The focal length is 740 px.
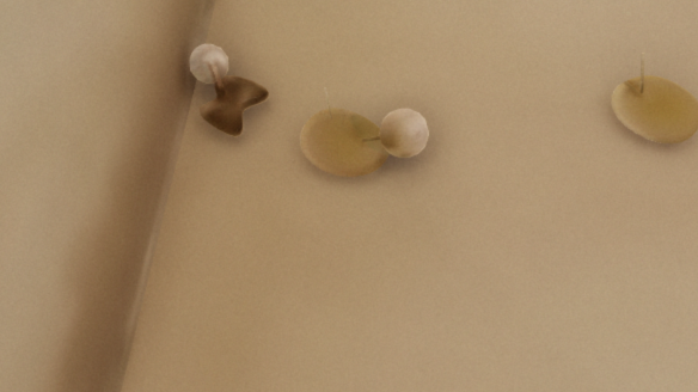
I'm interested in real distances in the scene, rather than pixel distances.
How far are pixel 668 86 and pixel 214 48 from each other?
9.2 centimetres

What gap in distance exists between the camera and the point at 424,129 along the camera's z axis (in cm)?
13.8

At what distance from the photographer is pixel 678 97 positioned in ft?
0.479

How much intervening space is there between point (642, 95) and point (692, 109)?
1.0 centimetres

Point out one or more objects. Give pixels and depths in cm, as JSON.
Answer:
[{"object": "pearl stud earring", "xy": [410, 136], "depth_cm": 13.6}, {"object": "gold disc stud earring", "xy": [654, 98], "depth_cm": 14.6}, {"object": "gold round earring", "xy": [344, 147], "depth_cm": 14.4}]

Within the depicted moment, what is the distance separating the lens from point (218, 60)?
0.150 m

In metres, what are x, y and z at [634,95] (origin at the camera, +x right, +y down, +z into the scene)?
(0.057, -0.020, 0.147)

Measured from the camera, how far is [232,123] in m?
0.147

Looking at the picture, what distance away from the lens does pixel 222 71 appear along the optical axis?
151 millimetres

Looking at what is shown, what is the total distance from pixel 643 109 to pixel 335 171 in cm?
6.2

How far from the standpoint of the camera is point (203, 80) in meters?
0.152

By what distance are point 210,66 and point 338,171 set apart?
3.4 cm

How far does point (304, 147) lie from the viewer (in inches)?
5.70

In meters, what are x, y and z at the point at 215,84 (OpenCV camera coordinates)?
(-0.027, -0.023, 0.152)

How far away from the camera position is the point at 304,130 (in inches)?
5.78
